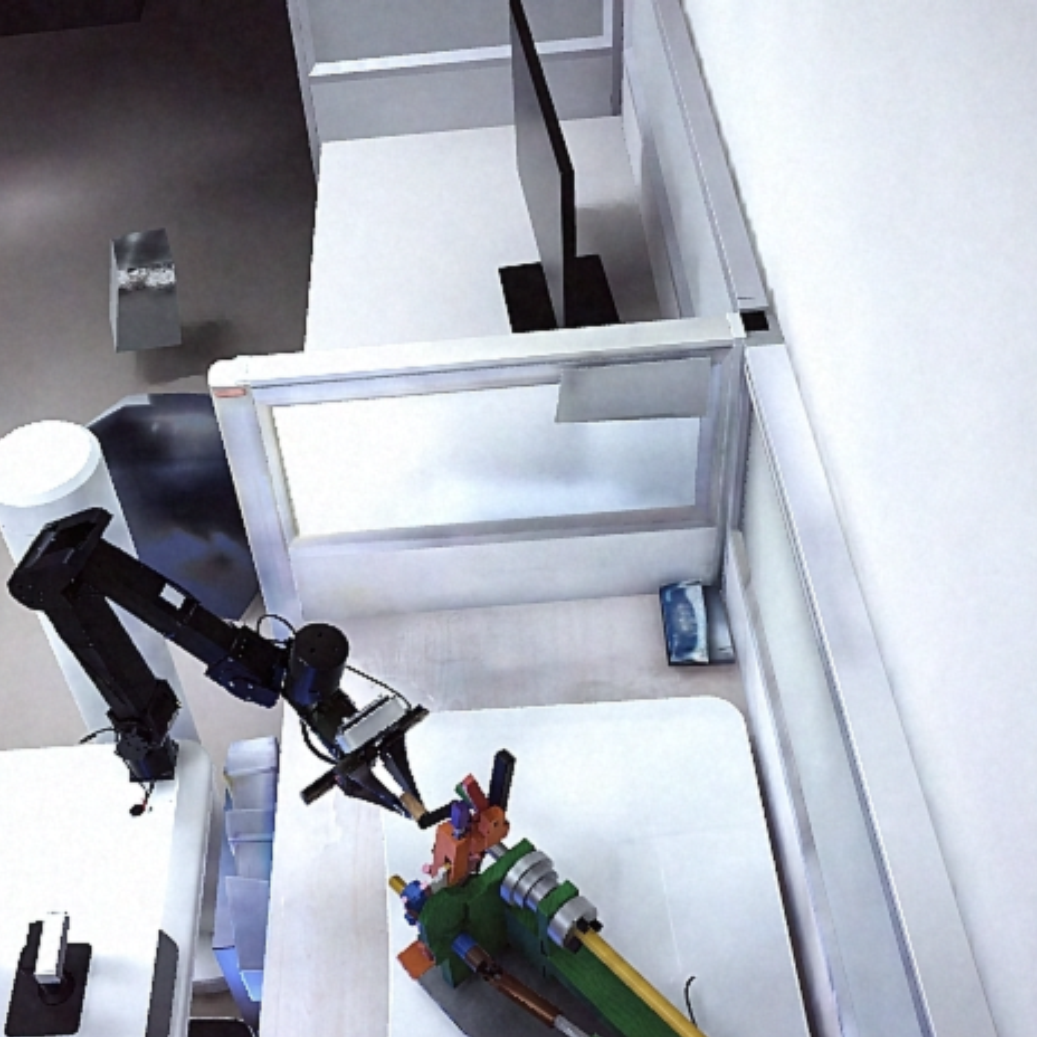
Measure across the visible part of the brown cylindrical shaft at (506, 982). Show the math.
Physical size ≈ 10.7 cm
Opposite edges: (467, 952), (554, 1019)
Apparent size = sqrt((554 - 467)^2 + (1019 - 952)^2) = 110 px
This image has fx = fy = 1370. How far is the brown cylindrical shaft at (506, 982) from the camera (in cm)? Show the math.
Distance = focal length * physical size / apparent size = 1370 * 10.7 / 110 = 133.3 cm
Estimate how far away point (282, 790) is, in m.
1.74
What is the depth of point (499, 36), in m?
2.65
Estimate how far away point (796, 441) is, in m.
1.43
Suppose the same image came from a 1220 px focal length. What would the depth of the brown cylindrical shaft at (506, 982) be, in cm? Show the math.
Distance = focal length * physical size / apparent size = 1220 * 10.7 / 110 = 118.7 cm
